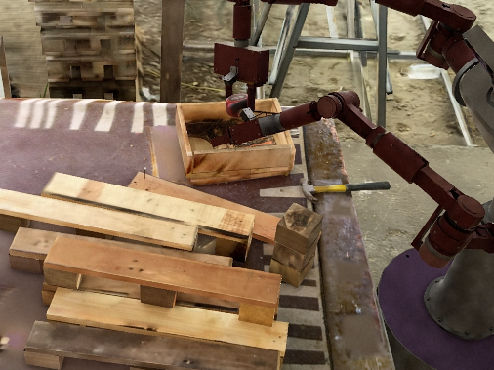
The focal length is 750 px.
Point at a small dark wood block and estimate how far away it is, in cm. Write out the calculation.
Position in the image: (308, 226)
Edge pixels: (288, 247), (308, 209)
Apparent size = √((308 - 288)² + (247 - 209)²) = 43 px
Actual size ≈ 10.8 cm
Depth = focal length · actual size / apparent size = 750 · 10.8 / 43 = 188.4 cm
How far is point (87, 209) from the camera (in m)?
1.947
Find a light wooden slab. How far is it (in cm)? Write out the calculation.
Position in the image: (216, 219)
Edge pixels: (44, 187), (251, 239)
Apparent size = √((251 - 44)² + (239 - 187)²) = 213 px
Actual size ≈ 57.2 cm
Depth = focal length · actual size / apparent size = 750 · 57.2 / 213 = 201.4 cm
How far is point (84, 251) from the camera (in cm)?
175.8
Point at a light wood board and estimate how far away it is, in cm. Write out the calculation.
Position in the image: (241, 335)
Edge pixels: (53, 297), (285, 348)
Apparent size = √((285 - 53)² + (348 - 297)²) = 238 px
Actual size ≈ 55.2 cm
Depth = focal length · actual size / apparent size = 750 · 55.2 / 238 = 173.9 cm
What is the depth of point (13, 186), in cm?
212.4
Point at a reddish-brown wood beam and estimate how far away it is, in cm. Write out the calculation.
Position in the image: (145, 268)
Edge pixels: (46, 257), (277, 301)
Apparent size = √((277 - 46)² + (301 - 257)²) = 235 px
Actual size ≈ 54.0 cm
Depth = focal length · actual size / apparent size = 750 · 54.0 / 235 = 172.3 cm
